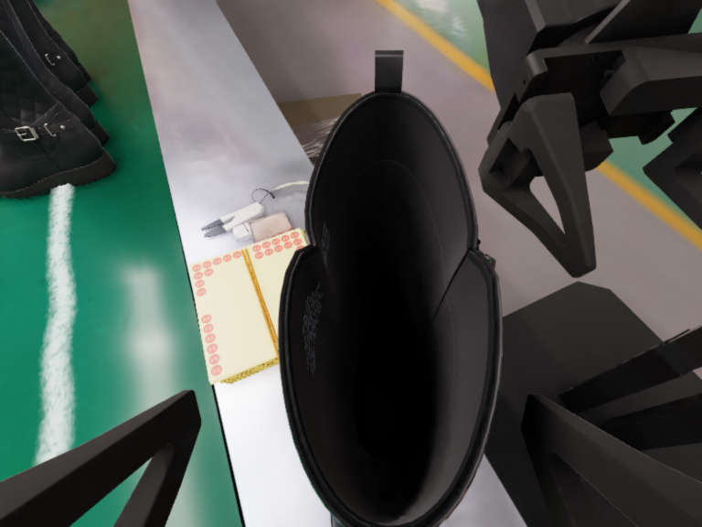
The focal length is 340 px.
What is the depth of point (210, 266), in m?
0.464
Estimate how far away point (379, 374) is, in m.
0.364
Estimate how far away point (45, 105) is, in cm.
54.6
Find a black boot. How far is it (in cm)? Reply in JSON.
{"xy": [426, 349], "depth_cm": 17.3}
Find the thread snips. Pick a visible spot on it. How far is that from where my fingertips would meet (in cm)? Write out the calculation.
Where the fingertips would meet: at (357, 408), depth: about 10.4 cm
Thread snips: at (255, 211), depth: about 53.9 cm
Ahead = object depth - fingertip depth = 53.9 - 10.4 = 43.5 cm
Right of the fingertips: about -15.3 cm
Down from the fingertips: about -12.6 cm
Straight-line distance = sqrt(ahead^2 + right^2 + down^2) = sqrt(43.5^2 + (-15.3)^2 + (-12.6)^2) = 47.8 cm
